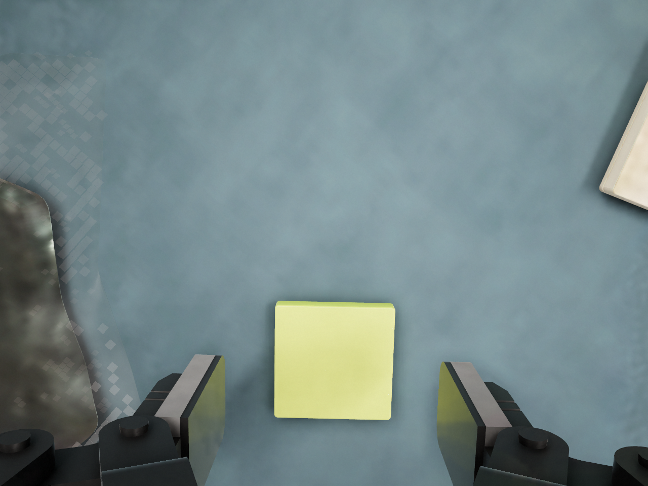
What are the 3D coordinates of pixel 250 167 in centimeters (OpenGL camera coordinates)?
(-2.1, 2.2, -17.7)

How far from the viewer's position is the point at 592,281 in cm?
18.2

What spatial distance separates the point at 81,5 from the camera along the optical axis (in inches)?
6.68

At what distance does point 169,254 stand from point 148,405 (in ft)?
0.201

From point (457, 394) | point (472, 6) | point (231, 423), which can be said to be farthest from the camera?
point (231, 423)

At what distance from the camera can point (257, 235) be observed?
18.0 centimetres

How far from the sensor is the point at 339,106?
0.174 m

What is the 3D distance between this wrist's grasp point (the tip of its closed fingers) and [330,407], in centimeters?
3.6

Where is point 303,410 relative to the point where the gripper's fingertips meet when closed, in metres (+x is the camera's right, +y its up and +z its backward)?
(-0.008, -0.012, -0.034)

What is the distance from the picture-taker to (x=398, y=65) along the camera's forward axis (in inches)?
6.76

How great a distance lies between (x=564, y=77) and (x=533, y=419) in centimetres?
10.4

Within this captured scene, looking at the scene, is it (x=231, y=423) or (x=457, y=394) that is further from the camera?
(x=231, y=423)

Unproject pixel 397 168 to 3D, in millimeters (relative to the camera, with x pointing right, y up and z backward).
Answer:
(21, 22, -176)

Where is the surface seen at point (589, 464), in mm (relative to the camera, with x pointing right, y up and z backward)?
(48, -40, -109)

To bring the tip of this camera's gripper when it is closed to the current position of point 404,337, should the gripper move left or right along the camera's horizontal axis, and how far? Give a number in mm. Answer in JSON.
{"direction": "right", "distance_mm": 23}

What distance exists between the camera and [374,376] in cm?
18.2

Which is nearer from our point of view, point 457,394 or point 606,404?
point 457,394

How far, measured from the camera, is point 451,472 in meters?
0.136

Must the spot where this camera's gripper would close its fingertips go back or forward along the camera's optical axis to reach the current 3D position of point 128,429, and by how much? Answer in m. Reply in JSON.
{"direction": "back", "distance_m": 0.045}

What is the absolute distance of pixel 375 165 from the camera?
0.579 feet

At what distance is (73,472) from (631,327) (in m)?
0.159

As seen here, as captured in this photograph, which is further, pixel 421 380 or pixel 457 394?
pixel 421 380

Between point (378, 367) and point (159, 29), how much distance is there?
0.116 meters

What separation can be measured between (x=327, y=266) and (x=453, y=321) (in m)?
0.042

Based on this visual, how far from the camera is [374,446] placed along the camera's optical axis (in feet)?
0.628

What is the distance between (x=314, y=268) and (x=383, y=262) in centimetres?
2.1

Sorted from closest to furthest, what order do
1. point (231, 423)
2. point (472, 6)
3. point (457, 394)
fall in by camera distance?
point (457, 394), point (472, 6), point (231, 423)
